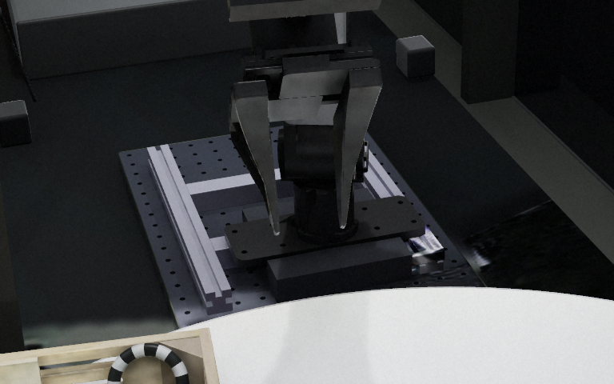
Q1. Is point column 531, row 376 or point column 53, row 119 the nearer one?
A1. The closer one is point column 531, row 376.

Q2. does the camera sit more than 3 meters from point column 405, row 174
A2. nope

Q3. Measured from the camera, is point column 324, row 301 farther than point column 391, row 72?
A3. nope

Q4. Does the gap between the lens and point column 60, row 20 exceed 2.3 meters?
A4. nope

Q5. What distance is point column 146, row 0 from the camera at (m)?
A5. Approximately 1.78 meters.

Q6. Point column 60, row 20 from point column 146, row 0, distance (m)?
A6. It comes to 0.13 meters.

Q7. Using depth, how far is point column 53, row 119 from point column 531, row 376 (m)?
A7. It comes to 0.88 meters.

